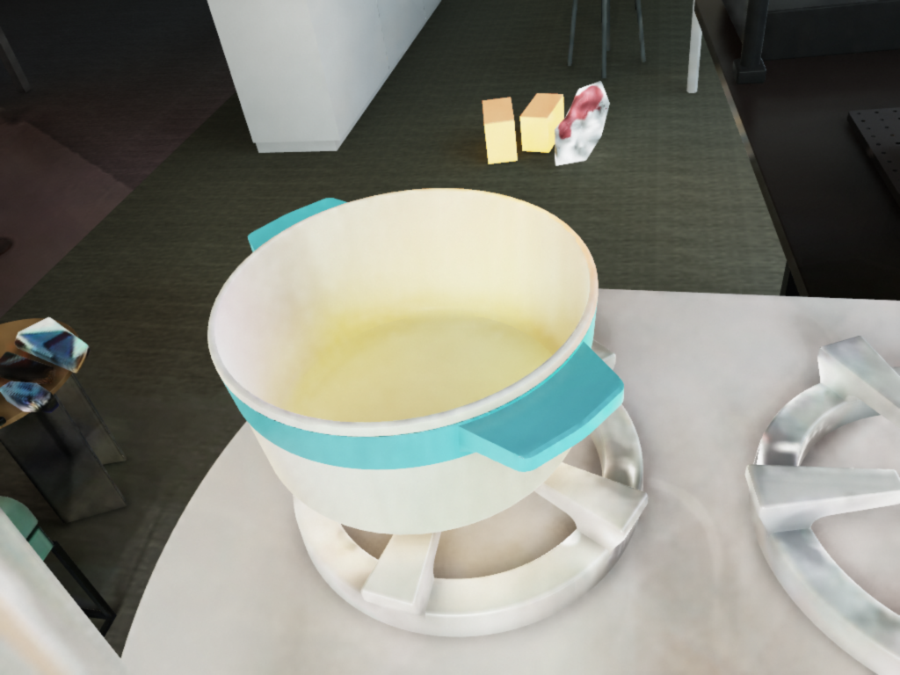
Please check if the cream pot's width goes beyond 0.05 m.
yes

